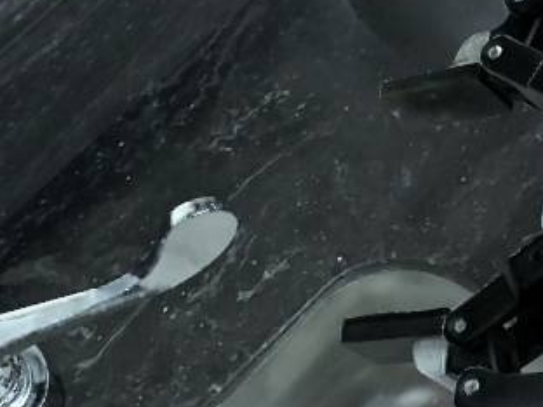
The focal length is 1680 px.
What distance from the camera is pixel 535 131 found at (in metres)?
0.67

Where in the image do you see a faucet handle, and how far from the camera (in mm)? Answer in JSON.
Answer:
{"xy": [180, 251], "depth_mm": 564}

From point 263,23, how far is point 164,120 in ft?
0.20

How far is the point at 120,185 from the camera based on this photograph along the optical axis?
674 millimetres

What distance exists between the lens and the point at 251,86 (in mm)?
689

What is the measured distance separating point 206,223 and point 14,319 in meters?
0.08

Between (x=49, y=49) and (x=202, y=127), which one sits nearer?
(x=49, y=49)

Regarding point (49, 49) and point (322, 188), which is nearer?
point (49, 49)

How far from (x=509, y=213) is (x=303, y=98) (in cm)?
9.7

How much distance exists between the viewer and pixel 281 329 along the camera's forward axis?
646mm

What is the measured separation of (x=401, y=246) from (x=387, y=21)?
0.10 meters

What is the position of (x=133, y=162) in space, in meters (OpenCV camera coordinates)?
(-0.056, -0.017, 0.678)

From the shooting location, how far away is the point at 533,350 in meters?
0.47

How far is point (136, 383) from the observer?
640 millimetres

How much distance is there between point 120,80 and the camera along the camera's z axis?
2.182 feet

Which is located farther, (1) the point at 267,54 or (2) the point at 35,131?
(1) the point at 267,54

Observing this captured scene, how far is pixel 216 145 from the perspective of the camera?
2.228 feet

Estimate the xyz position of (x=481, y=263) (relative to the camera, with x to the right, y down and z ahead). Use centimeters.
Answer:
(8.2, 2.3, 65.2)
